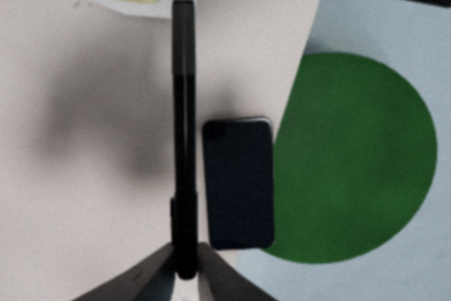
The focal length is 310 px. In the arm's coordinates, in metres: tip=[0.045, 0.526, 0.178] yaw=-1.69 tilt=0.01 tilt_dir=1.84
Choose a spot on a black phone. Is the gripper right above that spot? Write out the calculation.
Black phone: pixel (227, 143)
Going straight down, the gripper lands at: (199, 141)
Offset right in the image: about 0.029 m
Offset up in the image: about -0.001 m
Image right, in the arm's axes = (cos(yaw), sin(yaw)) = (cos(-1.69), sin(-1.69)) = (-0.119, -0.993)
Image up, in the arm's axes = (-sin(yaw), cos(yaw)) = (0.993, -0.119)
Move = offset right * image right + offset up * image up = 0.029 * (-0.119, -0.993) + (-0.001) * (0.993, -0.119) = (-0.004, -0.029) m
New position = tip + move = (0.045, 0.526) + (-0.004, -0.029) = (0.041, 0.497) m
Distance to move = sqrt((-0.004)^2 + (-0.029)^2) = 0.029 m
Lined up (within 0.02 m)? 0.029 >= 0.02, so no
